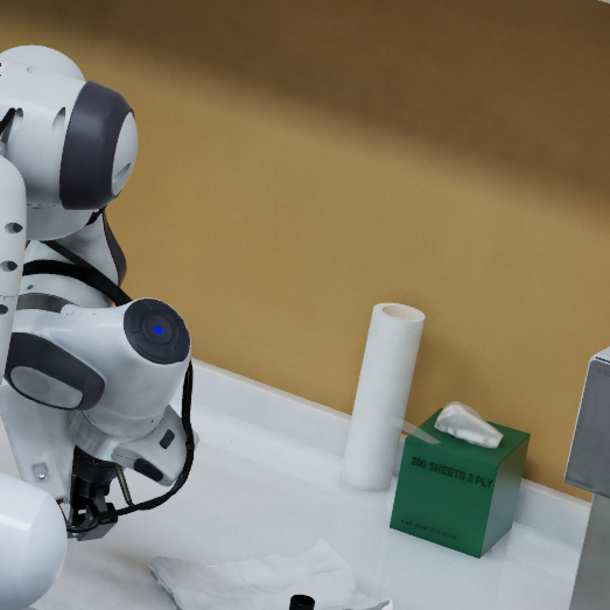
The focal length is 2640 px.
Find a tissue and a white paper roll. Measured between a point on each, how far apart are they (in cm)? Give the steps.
Tissue: pixel (455, 422), depth ≈ 294.7 cm
White paper roll: pixel (401, 324), depth ≈ 298.7 cm
Offset across the image ≈ 12.7 cm
Depth offset = 298.7 - 294.7 = 4.0 cm
Total distance = sqrt(offset across the image^2 + depth offset^2) = sqrt(12.7^2 + 4.0^2) = 13.3 cm
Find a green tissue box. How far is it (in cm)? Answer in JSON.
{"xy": [469, 509], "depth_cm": 293.2}
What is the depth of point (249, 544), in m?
2.869
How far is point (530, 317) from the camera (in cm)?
300.5
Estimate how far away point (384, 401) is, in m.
3.022
